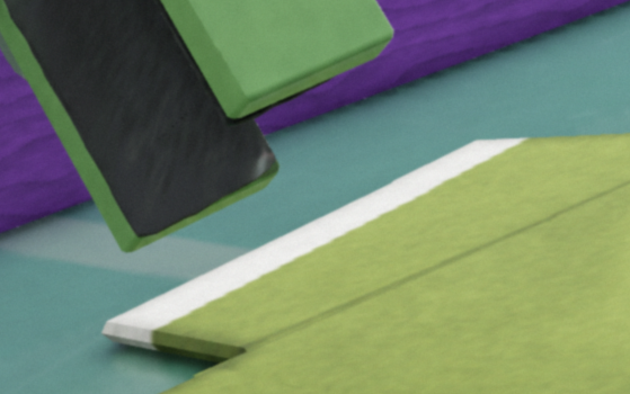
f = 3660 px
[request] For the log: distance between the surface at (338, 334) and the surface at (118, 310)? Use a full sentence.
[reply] The Euclidean distance from the surface at (338, 334) to the surface at (118, 310) measures 0.080 meters.
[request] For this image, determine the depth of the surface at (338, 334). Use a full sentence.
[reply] Seen from the camera, the surface at (338, 334) lies at a depth of 0.630 meters.
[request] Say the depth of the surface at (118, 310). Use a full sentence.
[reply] From the lens, the surface at (118, 310) is about 0.699 meters away.
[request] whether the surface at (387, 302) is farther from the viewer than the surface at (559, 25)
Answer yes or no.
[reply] No.
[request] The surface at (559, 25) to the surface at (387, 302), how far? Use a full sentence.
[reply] The 3D distance between the surface at (559, 25) and the surface at (387, 302) comes to 0.195 meters.
